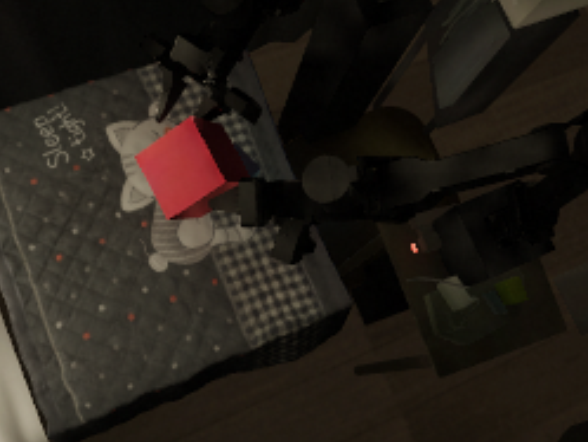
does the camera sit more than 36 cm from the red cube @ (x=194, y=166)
Yes
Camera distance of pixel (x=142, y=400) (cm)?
95.4 cm
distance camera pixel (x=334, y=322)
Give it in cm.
106.4 cm
